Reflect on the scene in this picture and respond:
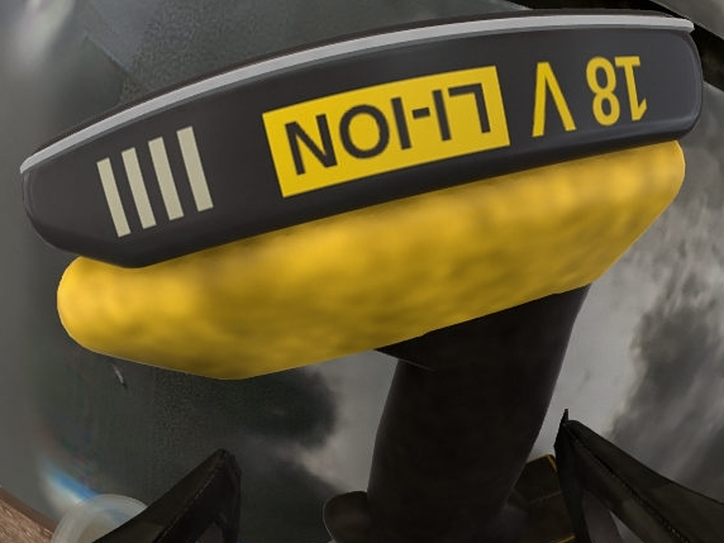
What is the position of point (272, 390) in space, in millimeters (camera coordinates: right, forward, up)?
(-31, 136, -42)

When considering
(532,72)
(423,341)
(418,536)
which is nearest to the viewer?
(532,72)

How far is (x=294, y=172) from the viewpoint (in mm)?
40

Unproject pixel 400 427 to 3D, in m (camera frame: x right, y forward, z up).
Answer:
(0.008, 0.083, -0.034)

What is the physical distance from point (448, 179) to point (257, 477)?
6.12 inches

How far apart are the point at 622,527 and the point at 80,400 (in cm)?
27.8

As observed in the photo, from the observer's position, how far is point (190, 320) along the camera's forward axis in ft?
0.153

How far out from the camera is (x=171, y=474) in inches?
6.17

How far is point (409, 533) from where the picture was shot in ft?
0.290

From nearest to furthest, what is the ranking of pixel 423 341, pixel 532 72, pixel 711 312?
pixel 532 72, pixel 423 341, pixel 711 312

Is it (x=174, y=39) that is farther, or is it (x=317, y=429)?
(x=317, y=429)

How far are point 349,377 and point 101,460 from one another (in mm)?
145

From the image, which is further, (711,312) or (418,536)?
(711,312)

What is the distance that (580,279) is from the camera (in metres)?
0.060

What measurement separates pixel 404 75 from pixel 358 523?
4.22 inches

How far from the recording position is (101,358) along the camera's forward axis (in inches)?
5.49

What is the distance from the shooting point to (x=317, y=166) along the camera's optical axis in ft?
0.130

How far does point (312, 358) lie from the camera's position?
0.204 feet

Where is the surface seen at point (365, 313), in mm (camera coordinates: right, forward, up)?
(0, 53, -5)

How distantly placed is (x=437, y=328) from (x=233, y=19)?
0.338 feet

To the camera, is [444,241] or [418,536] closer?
[444,241]

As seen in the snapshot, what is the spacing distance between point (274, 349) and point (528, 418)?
5.5cm

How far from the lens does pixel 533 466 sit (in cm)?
12.4
